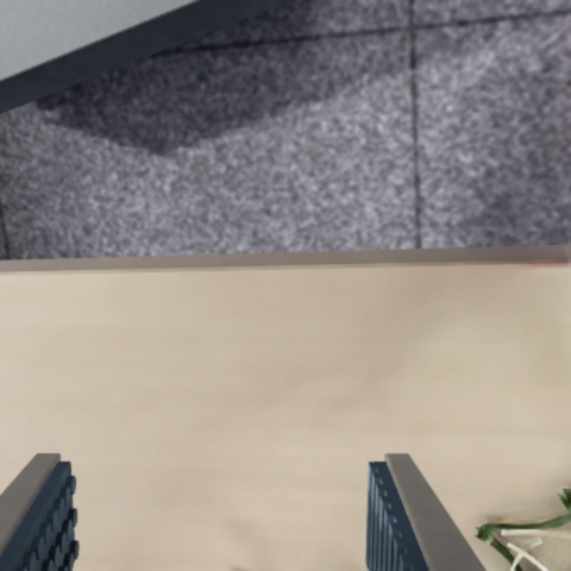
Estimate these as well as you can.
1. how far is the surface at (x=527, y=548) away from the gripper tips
148 millimetres
